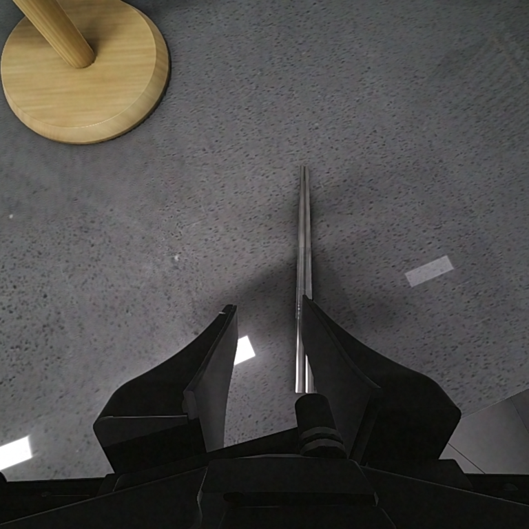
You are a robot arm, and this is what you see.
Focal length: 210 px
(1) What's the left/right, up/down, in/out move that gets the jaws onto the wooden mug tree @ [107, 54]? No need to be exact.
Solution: 14 cm left, 17 cm up and 15 cm forward in the hand's frame.
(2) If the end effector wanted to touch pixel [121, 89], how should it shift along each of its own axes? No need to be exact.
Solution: The hand-frame displacement from the fingertips to pixel [121, 89] is 13 cm left, 14 cm up and 13 cm forward.
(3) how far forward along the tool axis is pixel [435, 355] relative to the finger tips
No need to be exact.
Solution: Around 3 cm forward.
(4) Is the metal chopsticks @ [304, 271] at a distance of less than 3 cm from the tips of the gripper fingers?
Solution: nope
